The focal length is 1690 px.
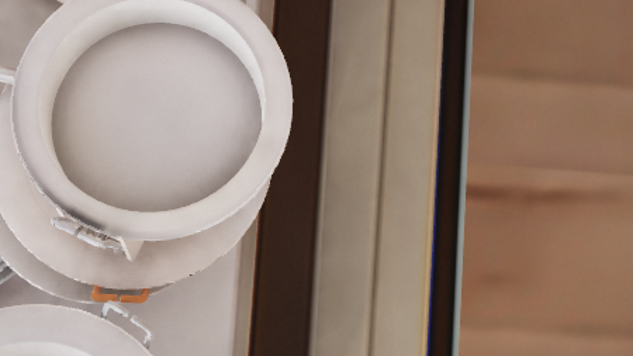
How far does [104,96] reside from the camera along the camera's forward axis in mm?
554

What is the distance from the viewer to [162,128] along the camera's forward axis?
552mm

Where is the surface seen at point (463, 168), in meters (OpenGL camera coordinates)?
(0.064, 0.004, -0.737)

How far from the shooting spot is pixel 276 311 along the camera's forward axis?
0.662 metres

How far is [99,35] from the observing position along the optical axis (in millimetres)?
556

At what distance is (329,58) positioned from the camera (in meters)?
0.711

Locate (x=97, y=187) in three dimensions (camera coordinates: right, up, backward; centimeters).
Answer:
(-7.0, -0.3, -54.7)

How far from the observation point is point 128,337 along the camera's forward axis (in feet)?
1.747

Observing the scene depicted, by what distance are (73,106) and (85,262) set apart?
0.052m

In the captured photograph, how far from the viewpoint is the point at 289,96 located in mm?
534

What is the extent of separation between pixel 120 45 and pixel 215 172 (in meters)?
0.054

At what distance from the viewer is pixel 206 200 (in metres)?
0.525

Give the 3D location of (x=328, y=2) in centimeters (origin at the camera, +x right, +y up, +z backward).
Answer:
(0.5, 7.5, -71.7)

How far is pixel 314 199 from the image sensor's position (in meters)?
0.689
